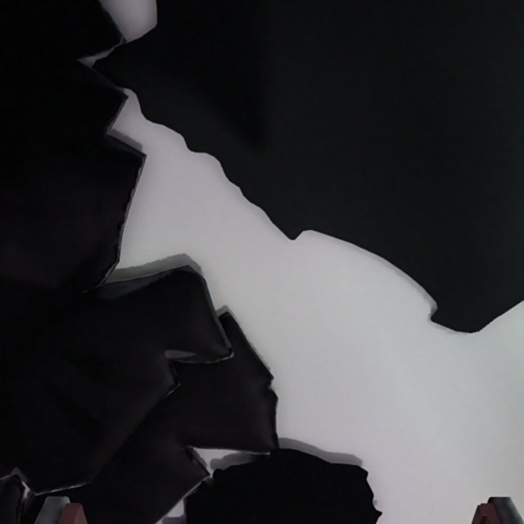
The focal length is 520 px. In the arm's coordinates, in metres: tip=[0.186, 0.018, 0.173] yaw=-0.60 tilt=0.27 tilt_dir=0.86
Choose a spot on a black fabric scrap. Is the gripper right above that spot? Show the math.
Black fabric scrap: at (206, 409)
Where the gripper would land: (262, 310)
Offset right in the image ≈ -0.025 m
Offset up in the image ≈ -0.045 m
Image right, in the arm's axes = (cos(yaw), sin(yaw)) = (cos(-0.60), sin(-0.60)) = (0.825, -0.565)
Image up, in the arm's axes = (-sin(yaw), cos(yaw)) = (0.565, 0.825)
Move = offset right × image right + offset up × image up = -0.025 × (0.825, -0.565) + (-0.045) × (0.565, 0.825) = (-0.046, -0.023) m
Goal = tip + move = (0.186, 0.018) + (-0.046, -0.023) = (0.140, -0.005) m
Length of the move = √((-0.046)² + (-0.023)²) = 0.051 m
Lined up (within 0.02 m)? 0.051 ≥ 0.02, so no
